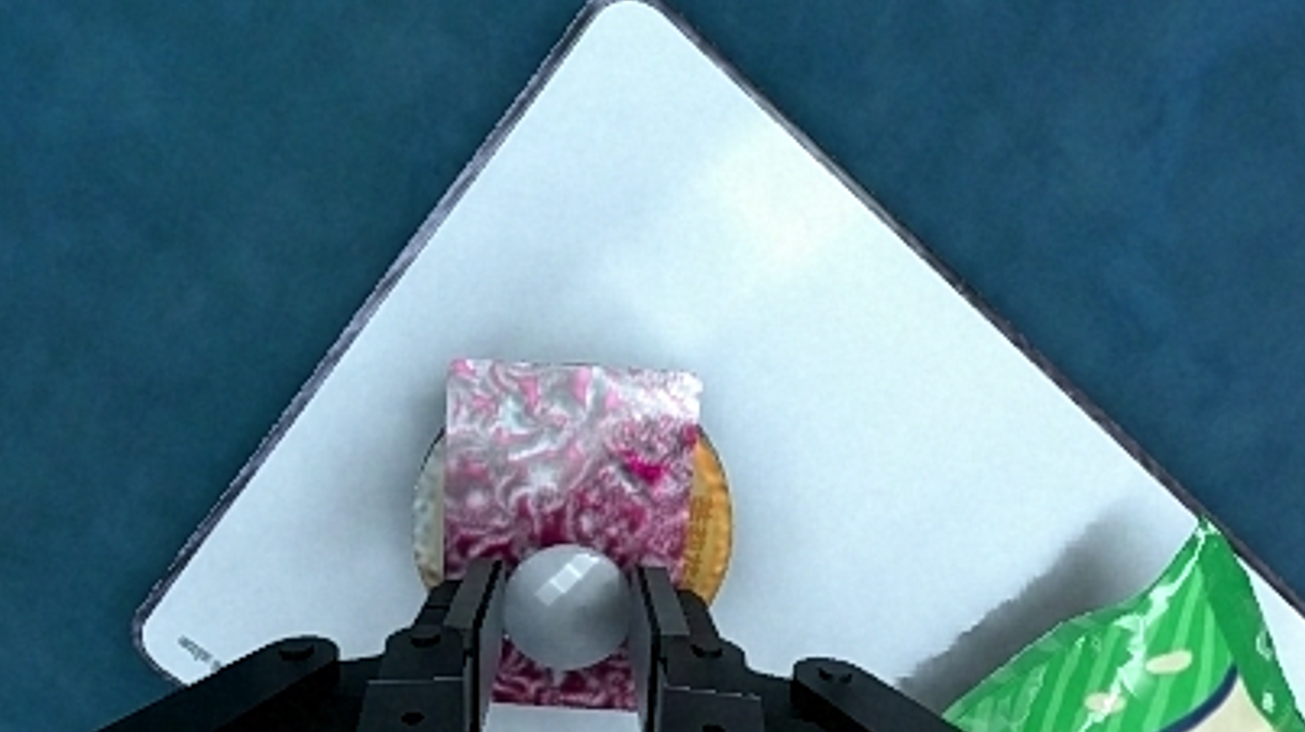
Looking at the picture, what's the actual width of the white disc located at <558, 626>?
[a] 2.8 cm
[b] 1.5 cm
[a] 2.8 cm
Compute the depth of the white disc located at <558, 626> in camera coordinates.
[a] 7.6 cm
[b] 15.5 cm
[b] 15.5 cm
